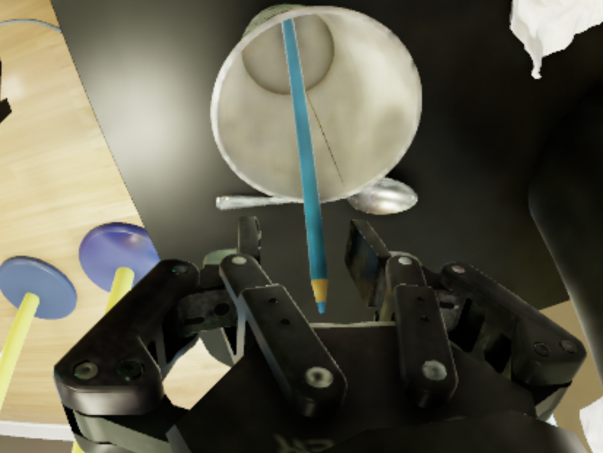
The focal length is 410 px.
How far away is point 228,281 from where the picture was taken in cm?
11.5

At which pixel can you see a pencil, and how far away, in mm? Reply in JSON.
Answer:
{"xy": [316, 259], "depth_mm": 169}

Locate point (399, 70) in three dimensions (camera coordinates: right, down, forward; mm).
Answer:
(45, -68, 167)

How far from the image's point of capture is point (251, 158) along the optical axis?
188 millimetres

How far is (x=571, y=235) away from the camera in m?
0.28

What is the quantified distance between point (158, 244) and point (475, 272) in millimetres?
277

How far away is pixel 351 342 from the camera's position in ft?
0.32

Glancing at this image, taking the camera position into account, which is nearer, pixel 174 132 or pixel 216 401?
pixel 216 401

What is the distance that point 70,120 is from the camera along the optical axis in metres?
0.95

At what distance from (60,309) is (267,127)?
1.51 m

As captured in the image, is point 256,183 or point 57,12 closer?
point 256,183

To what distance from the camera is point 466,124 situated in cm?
30.3

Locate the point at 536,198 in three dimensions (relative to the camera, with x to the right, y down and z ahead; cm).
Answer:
(22.1, -2.5, 33.6)

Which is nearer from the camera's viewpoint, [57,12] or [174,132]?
[57,12]

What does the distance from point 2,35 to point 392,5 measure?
3.391ft

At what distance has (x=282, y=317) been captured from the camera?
9.2 cm

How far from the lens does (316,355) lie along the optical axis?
8.1 cm

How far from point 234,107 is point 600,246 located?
10.40 inches
